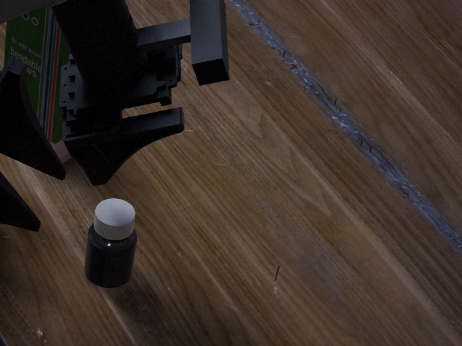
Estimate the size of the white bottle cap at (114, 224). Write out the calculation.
Actual size ≈ 4.1 cm
Edge pixels: (114, 198), (114, 240)
Size in pixels = 240 - 198 = 42 px
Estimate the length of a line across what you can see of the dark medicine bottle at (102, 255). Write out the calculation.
Actual size ≈ 4.6 cm
Edge pixels: (85, 254), (134, 259)
Size in pixels = sqrt((134 - 85)^2 + (259 - 254)^2) = 49 px
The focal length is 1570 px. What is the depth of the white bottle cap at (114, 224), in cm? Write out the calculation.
Distance from the camera = focal length * actual size / size in pixels = 1570 * 4.1 / 42 = 153.3 cm
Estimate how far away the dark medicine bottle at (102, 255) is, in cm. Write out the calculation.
Distance from the camera = focal length * actual size / size in pixels = 1570 * 4.6 / 49 = 147.4 cm
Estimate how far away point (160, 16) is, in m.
1.808
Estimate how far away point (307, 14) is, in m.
1.848
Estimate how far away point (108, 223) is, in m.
1.427
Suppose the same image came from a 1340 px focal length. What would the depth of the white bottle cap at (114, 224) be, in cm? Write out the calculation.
Distance from the camera = focal length * actual size / size in pixels = 1340 * 4.1 / 42 = 130.8 cm
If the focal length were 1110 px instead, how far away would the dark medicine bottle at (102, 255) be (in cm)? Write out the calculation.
Distance from the camera = focal length * actual size / size in pixels = 1110 * 4.6 / 49 = 104.2 cm
